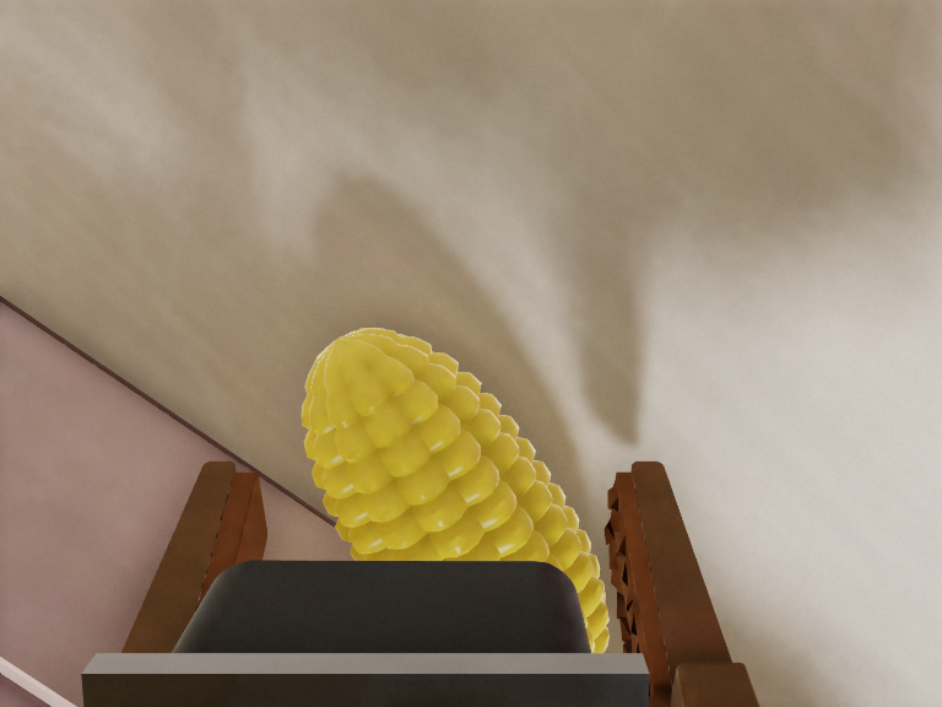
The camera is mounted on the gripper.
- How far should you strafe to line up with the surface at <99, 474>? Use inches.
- Left by 2.0 inches.
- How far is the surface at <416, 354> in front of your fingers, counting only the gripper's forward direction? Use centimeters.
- 0.6 centimeters.
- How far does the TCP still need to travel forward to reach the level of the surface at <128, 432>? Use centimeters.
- 2.2 centimeters.
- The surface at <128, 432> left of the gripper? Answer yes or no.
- Yes.
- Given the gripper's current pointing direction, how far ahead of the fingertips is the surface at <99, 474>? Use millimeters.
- 12 millimeters.
